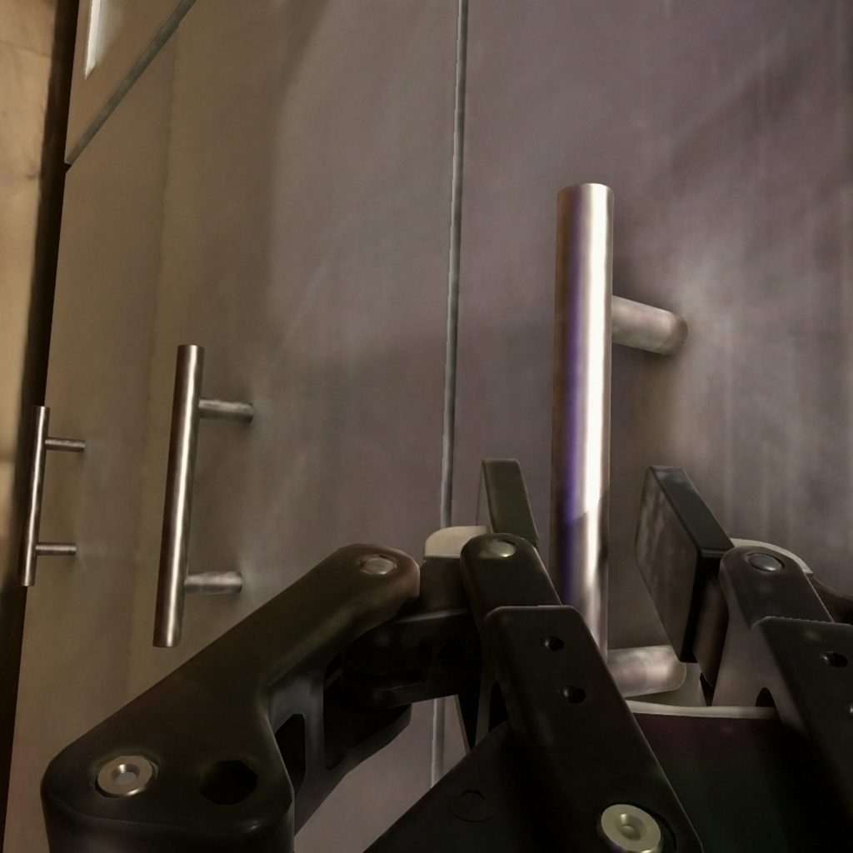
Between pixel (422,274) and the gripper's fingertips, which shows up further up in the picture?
Pixel (422,274).
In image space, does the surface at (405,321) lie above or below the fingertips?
Above.
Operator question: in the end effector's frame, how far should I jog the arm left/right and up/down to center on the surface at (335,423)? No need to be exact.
Left by 7 cm; down by 3 cm.
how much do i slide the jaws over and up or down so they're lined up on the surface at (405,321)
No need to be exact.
Left by 4 cm; up by 1 cm.
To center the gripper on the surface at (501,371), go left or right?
Left.
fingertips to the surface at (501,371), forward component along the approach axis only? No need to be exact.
8 cm.
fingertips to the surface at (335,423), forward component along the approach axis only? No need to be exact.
14 cm.
